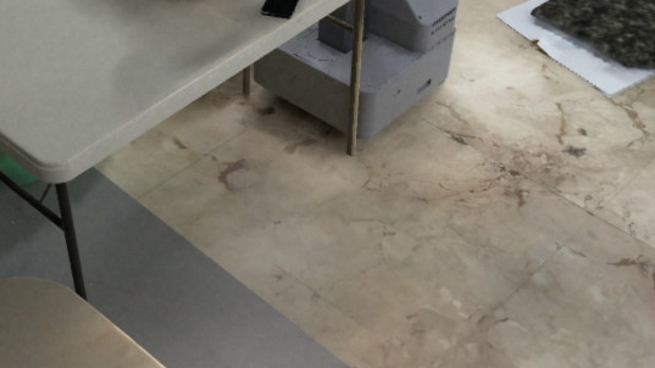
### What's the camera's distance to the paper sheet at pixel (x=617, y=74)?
11.1 feet

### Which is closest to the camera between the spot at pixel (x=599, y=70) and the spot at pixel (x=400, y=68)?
The spot at pixel (x=400, y=68)

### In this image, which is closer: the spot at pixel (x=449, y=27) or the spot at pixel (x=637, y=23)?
The spot at pixel (x=449, y=27)

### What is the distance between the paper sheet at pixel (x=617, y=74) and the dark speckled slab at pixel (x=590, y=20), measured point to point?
0.9 feet

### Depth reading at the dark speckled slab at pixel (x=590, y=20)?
11.6 feet

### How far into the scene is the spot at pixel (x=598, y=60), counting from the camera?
11.3 feet

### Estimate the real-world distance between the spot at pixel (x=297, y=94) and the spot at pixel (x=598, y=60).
3.7 feet

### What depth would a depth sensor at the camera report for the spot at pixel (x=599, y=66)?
11.2 feet

